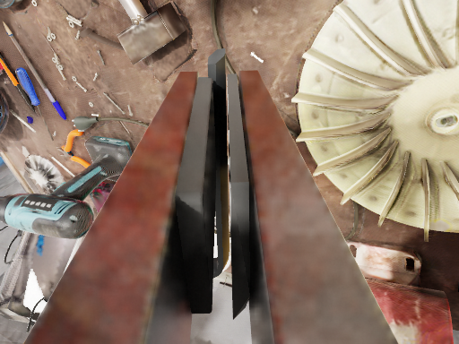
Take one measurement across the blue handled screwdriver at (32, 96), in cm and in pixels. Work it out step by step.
Actual span: about 13.1 cm
Endpoints: (18, 68), (53, 139)
Apparent span = sqrt((53 - 18)^2 + (139 - 68)^2) = 79 px
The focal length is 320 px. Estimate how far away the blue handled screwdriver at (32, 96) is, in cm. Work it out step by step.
Depth = focal length * actual span / apparent span = 320 * 13.1 / 79 = 53.1 cm
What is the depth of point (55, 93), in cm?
49.9
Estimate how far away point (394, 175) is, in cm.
32.5
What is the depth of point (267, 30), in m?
0.315
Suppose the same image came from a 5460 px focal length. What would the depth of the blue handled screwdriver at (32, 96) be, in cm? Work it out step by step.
Depth = focal length * actual span / apparent span = 5460 * 13.1 / 79 = 905.4 cm
